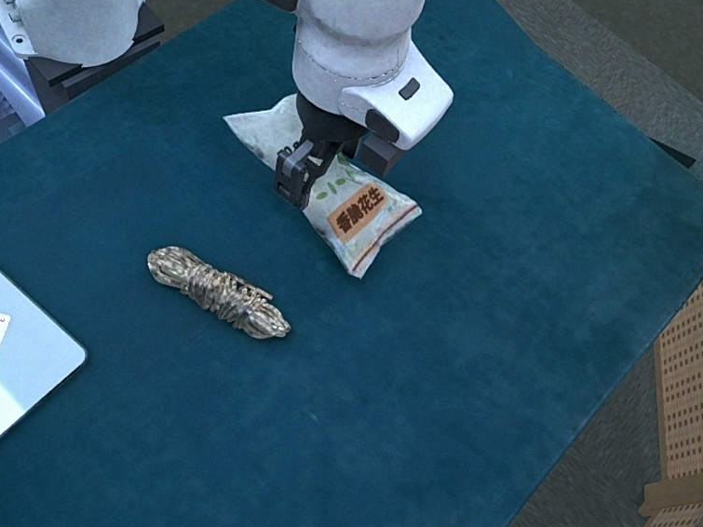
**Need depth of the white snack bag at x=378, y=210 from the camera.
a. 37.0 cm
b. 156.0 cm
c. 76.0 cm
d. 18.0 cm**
c. 76.0 cm

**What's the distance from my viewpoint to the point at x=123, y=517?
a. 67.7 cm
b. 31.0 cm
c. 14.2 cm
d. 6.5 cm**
a. 67.7 cm

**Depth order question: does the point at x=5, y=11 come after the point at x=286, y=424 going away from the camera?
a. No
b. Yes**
b. Yes

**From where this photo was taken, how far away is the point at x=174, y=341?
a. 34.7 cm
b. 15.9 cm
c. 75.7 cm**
c. 75.7 cm

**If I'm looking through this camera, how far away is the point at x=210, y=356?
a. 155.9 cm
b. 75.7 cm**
b. 75.7 cm

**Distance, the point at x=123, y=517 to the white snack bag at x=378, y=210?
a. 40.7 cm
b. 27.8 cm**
a. 40.7 cm

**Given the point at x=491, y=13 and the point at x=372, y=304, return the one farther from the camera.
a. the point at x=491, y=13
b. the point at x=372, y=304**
a. the point at x=491, y=13

